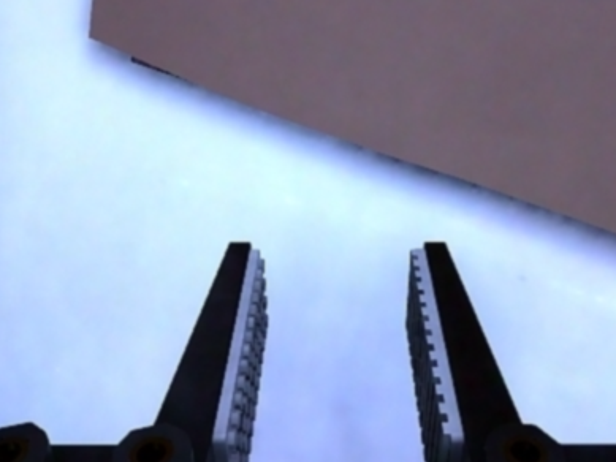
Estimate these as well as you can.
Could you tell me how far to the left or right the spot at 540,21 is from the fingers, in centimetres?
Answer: right: 6.7
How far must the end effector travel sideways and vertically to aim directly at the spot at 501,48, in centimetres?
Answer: right: 5.6 and up: 2.6
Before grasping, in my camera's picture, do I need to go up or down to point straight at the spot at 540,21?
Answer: up
